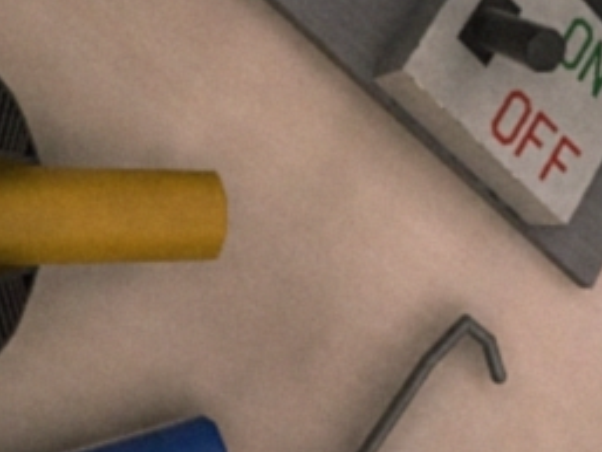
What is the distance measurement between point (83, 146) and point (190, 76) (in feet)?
0.122

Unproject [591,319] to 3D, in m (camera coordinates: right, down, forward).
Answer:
(0.109, 0.035, 0.293)

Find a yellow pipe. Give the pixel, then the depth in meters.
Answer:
(71, 218), 0.173 meters

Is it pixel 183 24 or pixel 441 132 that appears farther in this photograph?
pixel 441 132

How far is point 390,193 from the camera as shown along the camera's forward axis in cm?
25.5

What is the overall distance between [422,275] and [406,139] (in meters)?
0.045

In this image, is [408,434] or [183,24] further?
[408,434]

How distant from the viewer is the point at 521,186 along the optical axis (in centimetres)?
25.0

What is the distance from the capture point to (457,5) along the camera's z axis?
23.6 cm

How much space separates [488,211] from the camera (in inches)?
10.72

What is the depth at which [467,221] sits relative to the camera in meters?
0.269

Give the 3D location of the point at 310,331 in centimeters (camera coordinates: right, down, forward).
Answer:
(0.3, 3.3, 24.4)

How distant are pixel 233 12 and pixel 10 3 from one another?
0.203ft

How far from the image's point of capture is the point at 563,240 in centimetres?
27.8

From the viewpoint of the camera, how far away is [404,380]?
0.259 meters

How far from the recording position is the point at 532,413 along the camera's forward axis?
282 mm

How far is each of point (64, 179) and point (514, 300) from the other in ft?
0.550
